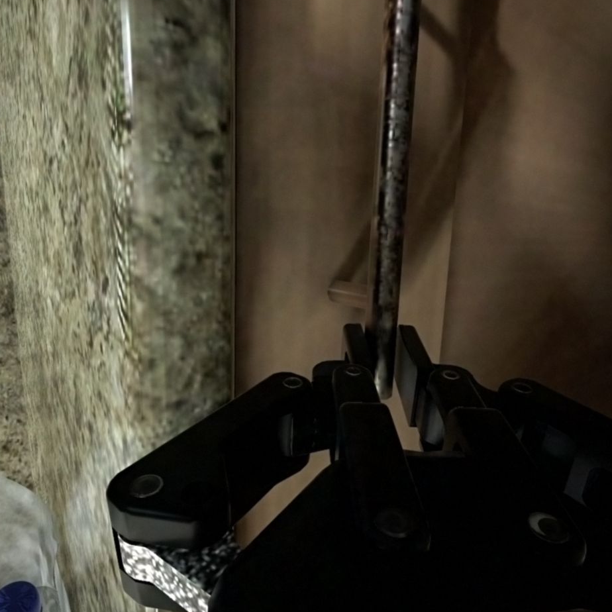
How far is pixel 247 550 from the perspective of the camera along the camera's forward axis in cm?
7.3

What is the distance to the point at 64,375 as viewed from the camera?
0.235 meters

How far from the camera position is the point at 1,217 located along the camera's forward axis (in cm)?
49.0

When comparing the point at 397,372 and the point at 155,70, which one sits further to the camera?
the point at 397,372

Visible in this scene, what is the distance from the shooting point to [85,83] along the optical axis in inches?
5.53

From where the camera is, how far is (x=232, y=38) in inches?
5.03

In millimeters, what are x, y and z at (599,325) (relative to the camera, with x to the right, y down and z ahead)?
(279, 19, 409)

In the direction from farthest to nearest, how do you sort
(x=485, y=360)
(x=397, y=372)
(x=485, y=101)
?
(x=485, y=360) > (x=485, y=101) > (x=397, y=372)

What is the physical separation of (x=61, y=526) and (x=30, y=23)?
0.317 meters

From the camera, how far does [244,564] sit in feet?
0.227

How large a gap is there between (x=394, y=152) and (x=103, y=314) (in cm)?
11.1

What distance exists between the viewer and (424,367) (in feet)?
0.440

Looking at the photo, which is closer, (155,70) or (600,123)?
(155,70)

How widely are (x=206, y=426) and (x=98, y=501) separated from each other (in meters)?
0.122

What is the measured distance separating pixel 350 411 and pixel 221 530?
36mm

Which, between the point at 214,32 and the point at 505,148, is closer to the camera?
the point at 214,32

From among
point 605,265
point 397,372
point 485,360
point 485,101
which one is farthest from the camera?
point 605,265

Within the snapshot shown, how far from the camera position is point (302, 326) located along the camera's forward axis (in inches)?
6.92

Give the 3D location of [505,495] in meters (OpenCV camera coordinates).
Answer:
(0.036, 0.034, 0.077)

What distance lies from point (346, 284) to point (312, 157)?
0.162 feet

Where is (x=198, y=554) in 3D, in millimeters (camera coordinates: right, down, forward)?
(-19, 45, 78)

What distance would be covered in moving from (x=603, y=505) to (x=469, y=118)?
0.208 meters

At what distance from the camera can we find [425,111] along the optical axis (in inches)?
7.83
